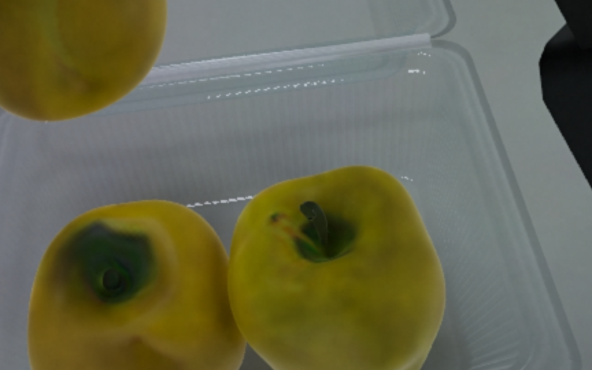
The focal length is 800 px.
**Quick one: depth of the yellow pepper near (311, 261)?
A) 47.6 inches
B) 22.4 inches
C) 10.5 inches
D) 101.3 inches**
C

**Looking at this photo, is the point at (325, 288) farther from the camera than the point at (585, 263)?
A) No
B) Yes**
A

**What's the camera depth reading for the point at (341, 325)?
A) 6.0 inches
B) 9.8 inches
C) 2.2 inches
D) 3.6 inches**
B

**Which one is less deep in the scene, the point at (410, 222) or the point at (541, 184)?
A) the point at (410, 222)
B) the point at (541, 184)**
A

